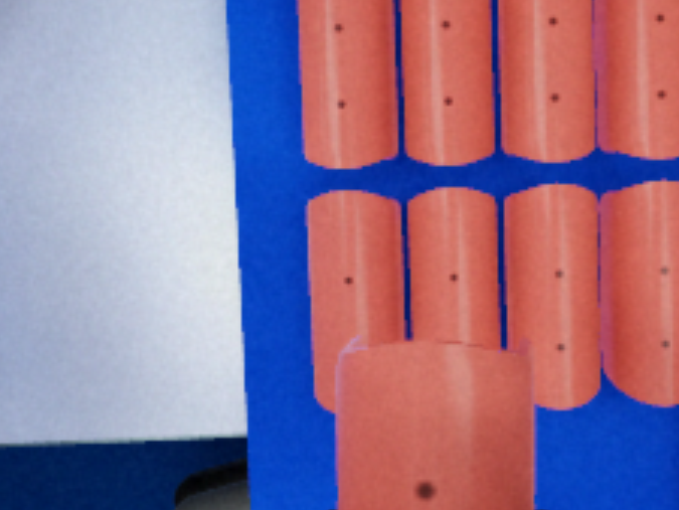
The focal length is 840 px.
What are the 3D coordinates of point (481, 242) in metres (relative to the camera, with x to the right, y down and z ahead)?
(0.048, -0.004, 0.281)

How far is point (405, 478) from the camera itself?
0.395 ft

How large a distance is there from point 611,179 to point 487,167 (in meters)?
0.05

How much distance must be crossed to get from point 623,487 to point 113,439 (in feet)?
0.65

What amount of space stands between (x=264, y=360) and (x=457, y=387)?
0.21 meters

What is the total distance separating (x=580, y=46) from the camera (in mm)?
271

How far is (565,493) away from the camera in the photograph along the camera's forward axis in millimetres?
314

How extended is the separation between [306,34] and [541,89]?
0.266 ft

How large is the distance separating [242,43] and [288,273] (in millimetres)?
86

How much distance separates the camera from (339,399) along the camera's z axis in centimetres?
13.0

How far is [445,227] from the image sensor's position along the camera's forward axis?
28.0 centimetres

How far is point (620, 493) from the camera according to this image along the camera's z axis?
1.020ft

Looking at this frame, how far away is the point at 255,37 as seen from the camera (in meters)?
0.32

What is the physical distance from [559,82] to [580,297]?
72mm

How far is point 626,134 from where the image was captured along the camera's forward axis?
0.27m

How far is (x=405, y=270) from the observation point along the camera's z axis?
315 mm

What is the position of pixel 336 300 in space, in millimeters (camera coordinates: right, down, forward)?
(0, 15, 287)

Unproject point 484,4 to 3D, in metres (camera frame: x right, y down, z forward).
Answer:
(0.049, -0.085, 0.278)
